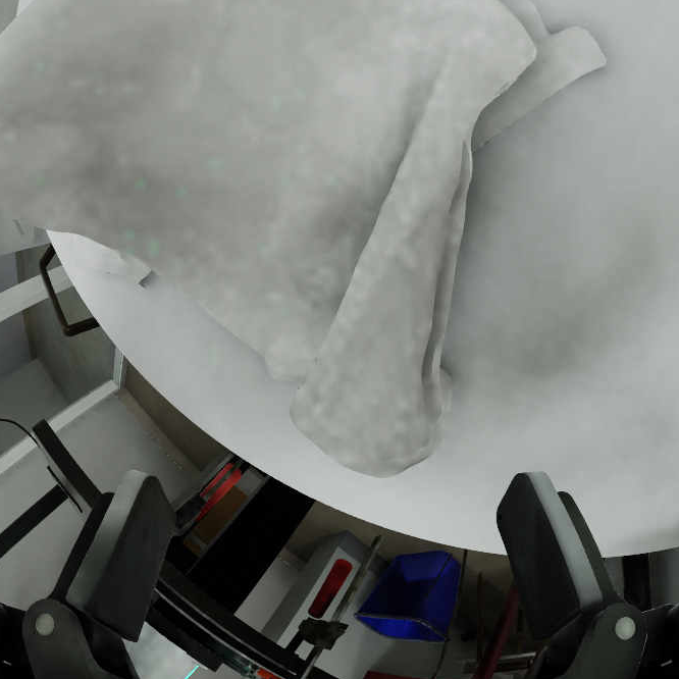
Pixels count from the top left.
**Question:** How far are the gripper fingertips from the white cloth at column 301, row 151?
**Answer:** About 4 inches.

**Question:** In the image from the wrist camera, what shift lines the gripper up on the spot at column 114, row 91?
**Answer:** Left 3 inches / up 4 inches.

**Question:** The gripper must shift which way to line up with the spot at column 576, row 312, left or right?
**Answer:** Right.

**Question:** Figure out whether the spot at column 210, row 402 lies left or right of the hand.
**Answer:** Left.

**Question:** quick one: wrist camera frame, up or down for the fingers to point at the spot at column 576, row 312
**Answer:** Up.

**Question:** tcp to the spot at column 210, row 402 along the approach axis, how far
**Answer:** About 5 inches.

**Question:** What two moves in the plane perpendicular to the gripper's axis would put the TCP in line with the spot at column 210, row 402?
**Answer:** Left 4 inches / down 4 inches.

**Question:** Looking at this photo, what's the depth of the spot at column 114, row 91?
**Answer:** About 3 inches.

